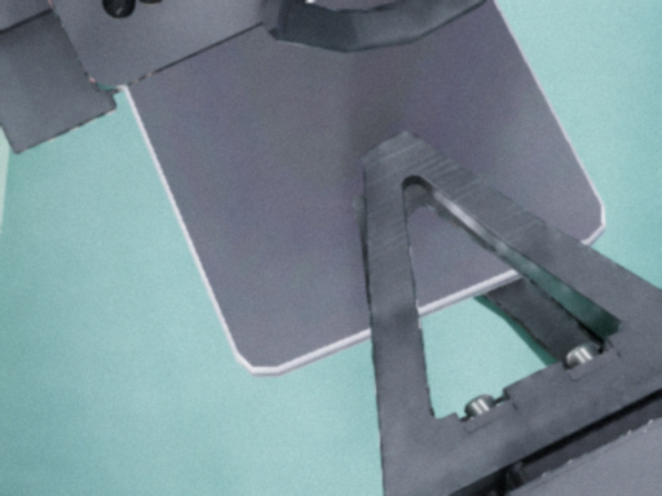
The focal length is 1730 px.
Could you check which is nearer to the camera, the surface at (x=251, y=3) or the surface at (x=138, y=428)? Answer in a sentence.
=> The surface at (x=251, y=3) is nearer.
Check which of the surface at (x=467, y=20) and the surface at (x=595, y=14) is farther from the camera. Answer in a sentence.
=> The surface at (x=595, y=14) lies farther out.
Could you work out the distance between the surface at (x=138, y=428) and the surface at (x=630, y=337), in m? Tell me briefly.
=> About 0.230 meters.
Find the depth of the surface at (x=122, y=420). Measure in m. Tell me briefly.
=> Roughly 0.508 meters.
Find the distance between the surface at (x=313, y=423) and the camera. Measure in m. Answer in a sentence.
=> I'd say 0.507 meters.
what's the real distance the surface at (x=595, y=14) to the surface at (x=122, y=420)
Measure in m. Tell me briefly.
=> Close to 0.190 meters.
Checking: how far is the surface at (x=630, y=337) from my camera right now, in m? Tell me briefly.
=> 0.308 meters or so.
